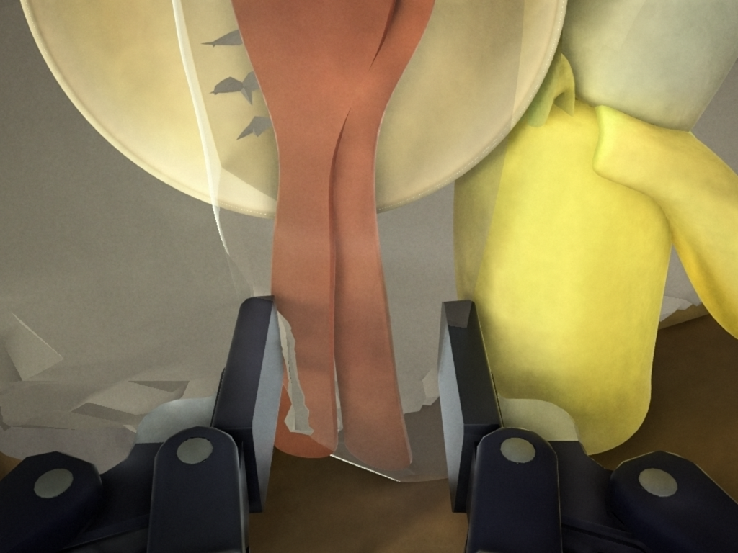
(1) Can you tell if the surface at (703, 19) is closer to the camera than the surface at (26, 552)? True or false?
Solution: False.
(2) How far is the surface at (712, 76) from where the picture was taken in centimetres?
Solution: 12.2 centimetres.
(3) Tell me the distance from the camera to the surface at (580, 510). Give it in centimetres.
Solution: 10.3 centimetres.
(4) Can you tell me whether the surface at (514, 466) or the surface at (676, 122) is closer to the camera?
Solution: The surface at (514, 466).
